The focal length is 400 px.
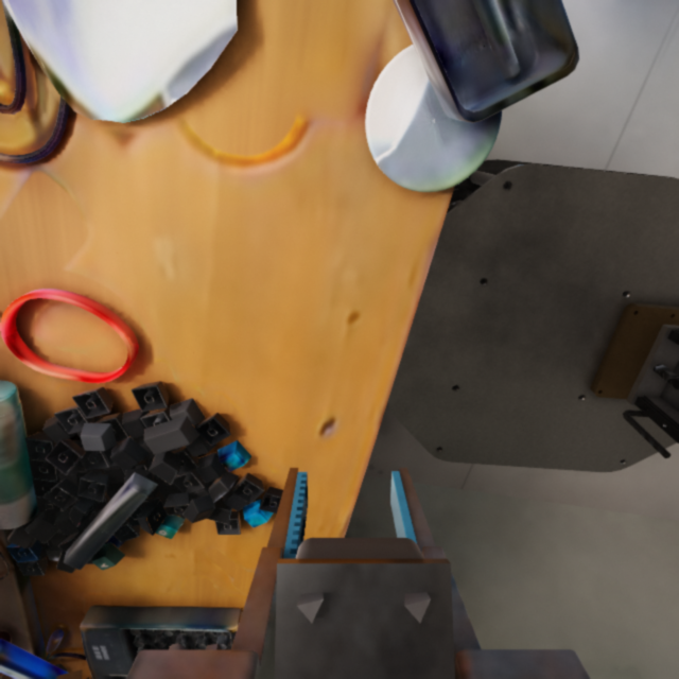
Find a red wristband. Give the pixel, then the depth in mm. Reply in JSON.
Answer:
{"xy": [11, 310], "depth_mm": 234}

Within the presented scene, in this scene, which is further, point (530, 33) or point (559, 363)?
point (559, 363)

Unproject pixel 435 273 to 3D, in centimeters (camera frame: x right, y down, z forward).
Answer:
(14.7, -10.1, 61.8)

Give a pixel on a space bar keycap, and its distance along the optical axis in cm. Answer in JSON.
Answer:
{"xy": [109, 519], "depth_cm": 28.2}

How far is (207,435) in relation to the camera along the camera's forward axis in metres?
0.278

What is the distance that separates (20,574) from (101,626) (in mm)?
82

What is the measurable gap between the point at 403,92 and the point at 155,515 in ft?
1.026

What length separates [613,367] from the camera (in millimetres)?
676

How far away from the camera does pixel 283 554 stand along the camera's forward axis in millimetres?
125

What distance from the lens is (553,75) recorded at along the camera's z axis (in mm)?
163

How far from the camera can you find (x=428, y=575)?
2.46 inches

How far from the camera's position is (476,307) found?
2.108ft

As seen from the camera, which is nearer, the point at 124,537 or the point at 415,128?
the point at 415,128

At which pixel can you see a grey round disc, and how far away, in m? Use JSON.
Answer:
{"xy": [402, 125], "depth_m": 0.196}

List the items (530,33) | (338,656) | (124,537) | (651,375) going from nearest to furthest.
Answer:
(338,656) → (530,33) → (124,537) → (651,375)

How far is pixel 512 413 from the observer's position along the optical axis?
0.735m

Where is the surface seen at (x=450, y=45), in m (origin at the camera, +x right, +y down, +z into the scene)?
(0.049, -0.131, 0.179)

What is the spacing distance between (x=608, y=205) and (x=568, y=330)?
7.73 inches

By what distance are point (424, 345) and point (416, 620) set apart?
2.053 feet

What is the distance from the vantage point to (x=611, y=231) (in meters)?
0.591
